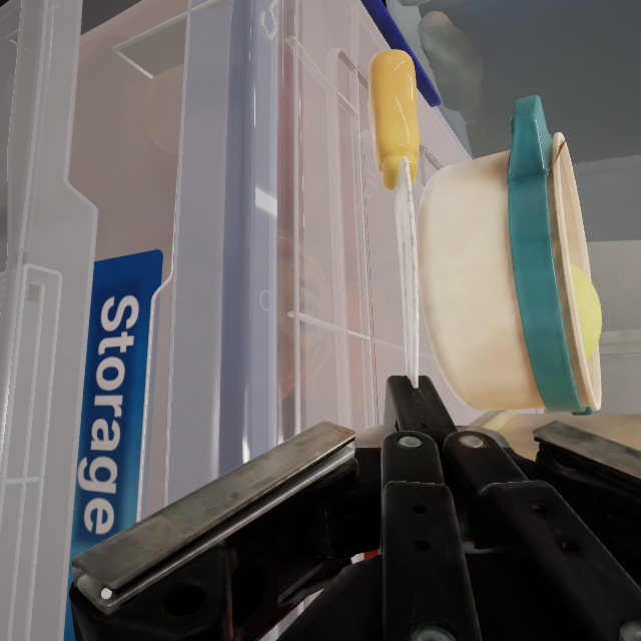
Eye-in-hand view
Question: From the camera's point of view, which is nearer: the utensil located at 386,65 or the spot at pixel 354,565?
Answer: That's the spot at pixel 354,565.

Question: Is the spot at pixel 315,436 nearer to the point the photo was taken from than the cream cylinder located at 503,227? Answer yes or no.
Answer: yes

Question: Length of the straight line joining the cream cylinder located at 503,227 and the spot at pixel 315,436?
Answer: Just about 139 mm.

Question: I need to know if the spot at pixel 156,637 is closer than 30 mm to the camera. Answer yes or no.
Answer: no

Question: Which has the larger distance to the camera, the spot at pixel 454,206 or the spot at pixel 457,579?
Answer: The spot at pixel 454,206 is more distant.

